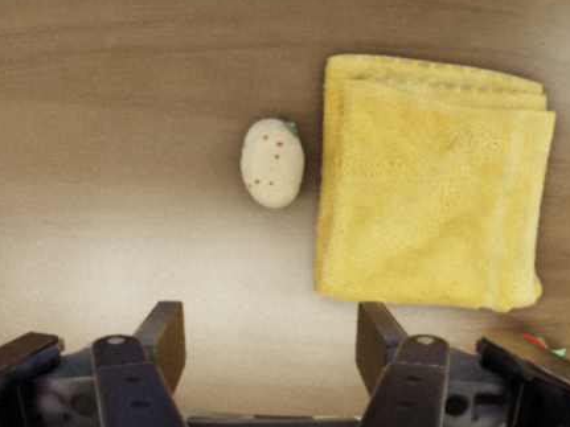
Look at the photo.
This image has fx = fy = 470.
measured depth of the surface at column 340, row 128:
30.9 cm.
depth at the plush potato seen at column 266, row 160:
29.8 cm.
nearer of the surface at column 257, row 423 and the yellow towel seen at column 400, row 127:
The surface at column 257, row 423.
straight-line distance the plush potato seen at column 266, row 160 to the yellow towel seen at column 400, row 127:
9.6 cm.
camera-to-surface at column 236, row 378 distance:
35.3 cm.
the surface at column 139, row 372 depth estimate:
7.4 cm.
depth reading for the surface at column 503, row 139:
31.1 cm.
